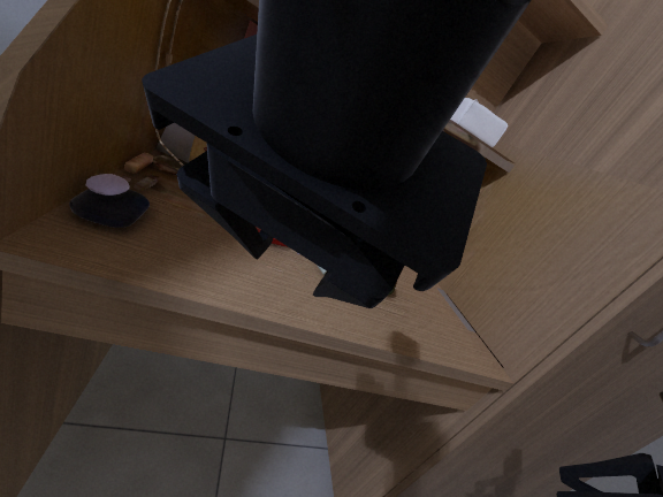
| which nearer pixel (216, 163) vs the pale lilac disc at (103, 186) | pixel (216, 163) |
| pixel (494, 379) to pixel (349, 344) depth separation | 11.4 centimeters |
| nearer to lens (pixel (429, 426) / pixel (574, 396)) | pixel (574, 396) |
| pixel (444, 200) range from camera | 8.9 centimeters |
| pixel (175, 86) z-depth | 8.2 centimeters |
